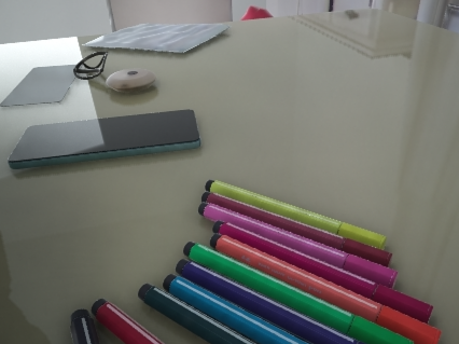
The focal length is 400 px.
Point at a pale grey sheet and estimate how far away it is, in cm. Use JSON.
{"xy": [167, 42], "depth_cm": 63.6}
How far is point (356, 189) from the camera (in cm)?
29.4
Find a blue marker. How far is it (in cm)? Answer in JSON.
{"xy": [238, 317], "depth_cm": 19.1}
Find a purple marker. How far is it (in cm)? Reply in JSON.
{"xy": [191, 273], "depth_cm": 21.8}
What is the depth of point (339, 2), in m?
1.537
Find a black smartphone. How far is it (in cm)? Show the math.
Location: (97, 143)
Edge pixels: (14, 148), (198, 127)
Apparent span = sqrt((198 - 14)^2 + (148 - 127)^2) = 185 px
True span: about 16.2 cm
Depth = focal length * true span / apparent span = 400 * 16.2 / 185 = 35.0 cm
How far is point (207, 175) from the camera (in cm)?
31.9
